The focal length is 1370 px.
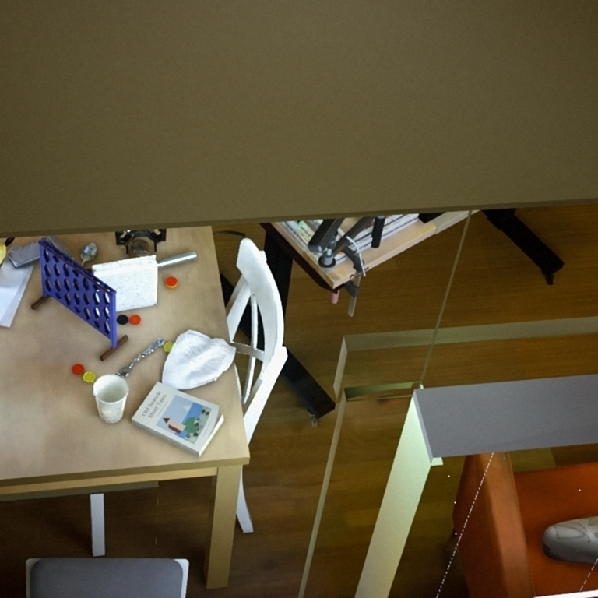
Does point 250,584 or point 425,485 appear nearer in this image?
point 250,584

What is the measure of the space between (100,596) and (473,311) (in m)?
1.88

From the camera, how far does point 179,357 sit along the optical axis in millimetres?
3629

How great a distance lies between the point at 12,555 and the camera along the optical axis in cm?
406.6

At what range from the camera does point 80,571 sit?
3525 mm

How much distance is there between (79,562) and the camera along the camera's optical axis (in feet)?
11.63

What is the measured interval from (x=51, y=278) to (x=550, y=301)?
2.00 meters

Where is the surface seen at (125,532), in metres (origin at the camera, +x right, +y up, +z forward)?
(-0.523, -0.705, 4.149)

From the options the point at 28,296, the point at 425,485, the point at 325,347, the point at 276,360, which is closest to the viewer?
the point at 276,360

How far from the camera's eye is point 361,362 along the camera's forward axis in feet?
15.19

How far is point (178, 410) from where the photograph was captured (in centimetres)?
351.4

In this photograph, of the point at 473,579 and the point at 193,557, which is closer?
the point at 473,579

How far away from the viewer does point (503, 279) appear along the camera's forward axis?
16.144 feet

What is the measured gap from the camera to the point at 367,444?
4.43 meters

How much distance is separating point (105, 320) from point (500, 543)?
116.5 centimetres

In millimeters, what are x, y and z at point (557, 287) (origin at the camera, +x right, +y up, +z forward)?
(928, 40, 4921)

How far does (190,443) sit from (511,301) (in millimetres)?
1770
